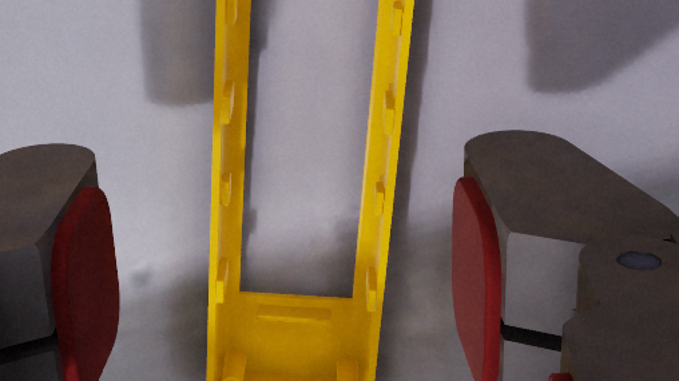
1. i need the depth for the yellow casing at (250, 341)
275 mm
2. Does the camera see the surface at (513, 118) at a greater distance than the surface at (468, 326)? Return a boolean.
true
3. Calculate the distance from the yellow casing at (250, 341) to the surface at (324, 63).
73 mm
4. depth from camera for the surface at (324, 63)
251 mm
